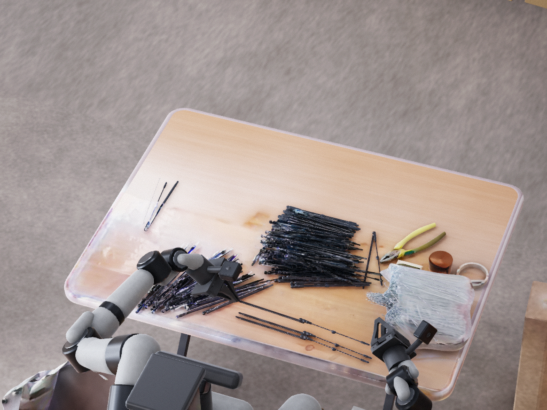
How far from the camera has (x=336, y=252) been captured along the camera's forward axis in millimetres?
4093

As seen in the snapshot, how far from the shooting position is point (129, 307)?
3.73 m

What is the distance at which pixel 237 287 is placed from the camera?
406.1cm

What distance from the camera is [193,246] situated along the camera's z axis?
416.1 cm

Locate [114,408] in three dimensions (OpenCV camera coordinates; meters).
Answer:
(-0.322, 0.411, 3.357)

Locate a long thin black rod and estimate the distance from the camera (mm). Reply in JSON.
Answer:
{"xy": [301, 319], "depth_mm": 3902}

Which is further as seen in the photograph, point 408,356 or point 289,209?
point 289,209

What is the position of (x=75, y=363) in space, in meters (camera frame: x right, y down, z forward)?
(-0.431, 0.344, 3.606)

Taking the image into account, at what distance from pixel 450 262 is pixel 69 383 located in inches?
38.86

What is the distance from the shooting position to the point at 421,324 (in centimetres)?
372.0

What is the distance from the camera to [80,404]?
4150mm

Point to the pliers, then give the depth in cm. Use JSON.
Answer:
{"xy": [396, 250], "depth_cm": 412.9}

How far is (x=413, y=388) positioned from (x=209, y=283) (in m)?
0.56

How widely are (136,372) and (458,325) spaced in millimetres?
883

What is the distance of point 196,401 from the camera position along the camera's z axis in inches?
122.20

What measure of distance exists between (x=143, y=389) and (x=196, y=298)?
0.98 meters

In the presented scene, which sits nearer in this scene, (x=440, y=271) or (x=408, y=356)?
(x=408, y=356)

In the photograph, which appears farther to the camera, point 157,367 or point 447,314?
point 447,314

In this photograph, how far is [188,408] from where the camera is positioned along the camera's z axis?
306.1cm
